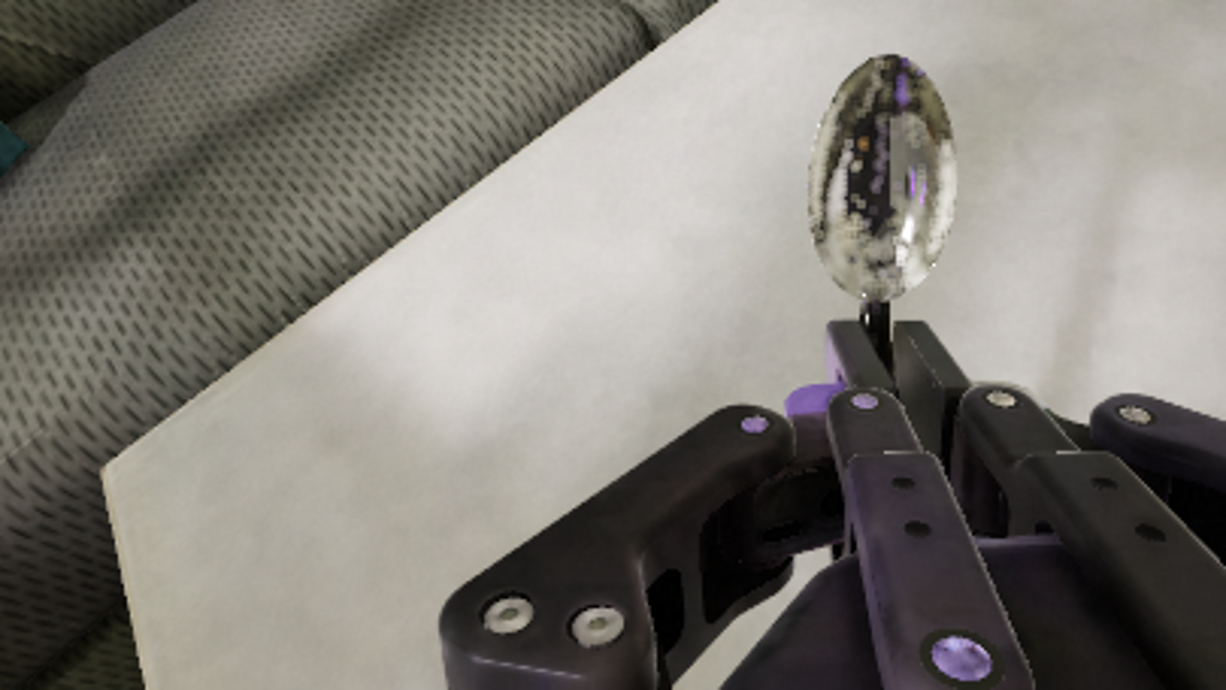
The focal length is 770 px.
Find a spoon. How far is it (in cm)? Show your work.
Pixel: (888, 231)
Edges: (808, 217), (952, 217)
Apparent size = 952 - 808 = 144 px
True size ≈ 2.9 cm
Depth = focal length * true size / apparent size = 770 * 2.9 / 144 = 15.5 cm
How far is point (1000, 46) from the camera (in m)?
0.471
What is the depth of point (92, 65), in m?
0.816
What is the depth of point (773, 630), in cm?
8.1
